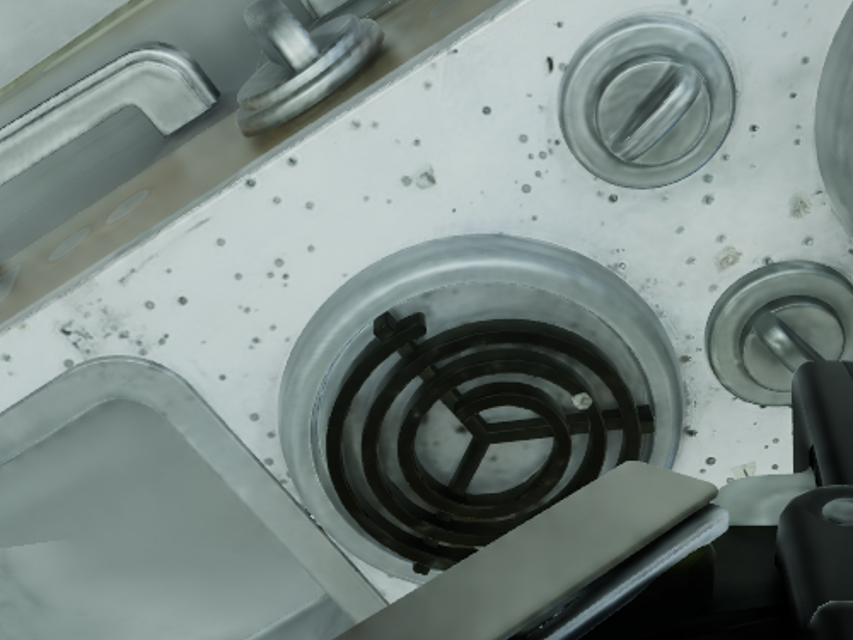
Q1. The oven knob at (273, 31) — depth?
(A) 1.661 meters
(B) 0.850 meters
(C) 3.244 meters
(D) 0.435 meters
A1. D

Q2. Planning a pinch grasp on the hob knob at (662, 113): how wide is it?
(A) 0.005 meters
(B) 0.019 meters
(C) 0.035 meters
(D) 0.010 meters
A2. C

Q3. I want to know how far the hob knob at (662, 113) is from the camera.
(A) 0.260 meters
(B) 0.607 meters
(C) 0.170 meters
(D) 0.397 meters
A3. D

